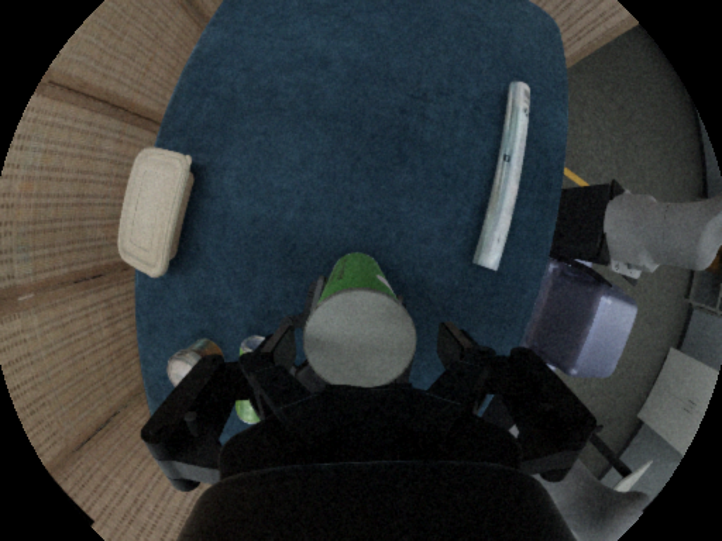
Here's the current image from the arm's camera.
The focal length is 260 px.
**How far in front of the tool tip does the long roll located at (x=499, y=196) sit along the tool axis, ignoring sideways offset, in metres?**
0.173 m

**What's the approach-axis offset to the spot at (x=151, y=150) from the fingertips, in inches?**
5.5 in

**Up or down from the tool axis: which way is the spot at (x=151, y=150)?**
up

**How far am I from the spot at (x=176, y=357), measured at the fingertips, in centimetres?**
31.7 cm

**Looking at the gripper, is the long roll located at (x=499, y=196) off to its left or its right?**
right

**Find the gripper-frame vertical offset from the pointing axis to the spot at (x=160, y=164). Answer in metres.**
up by 0.170 m

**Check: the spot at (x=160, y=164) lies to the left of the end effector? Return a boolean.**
true

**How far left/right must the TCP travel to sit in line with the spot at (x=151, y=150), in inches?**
left by 12.3 in

